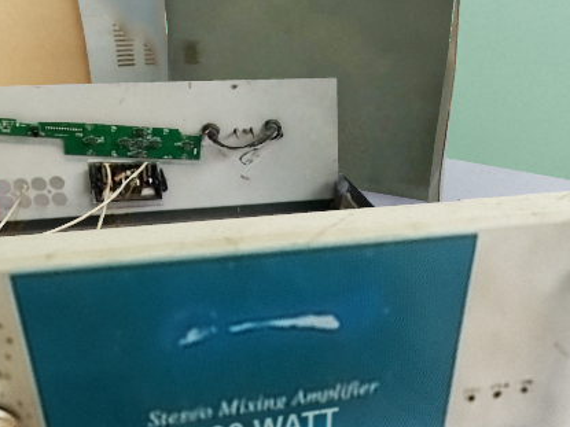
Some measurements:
Q: Depth check: is the surface at <298, 89> in front of the surface at <191, 66> from the camera's point of view?
A: yes
Q: Estimate how far the surface at <225, 180> lies from the surface at <366, 58> in the physical scene. No need to be exact. Spell it out.
A: twenty-one centimetres
Q: Which of these two is further from the camera: the surface at <149, 78>, the surface at <87, 85>?
A: the surface at <149, 78>
Q: For this image, determine the depth of the surface at <366, 58>. No need to be exact. Spell it out.
A: fifty-seven centimetres
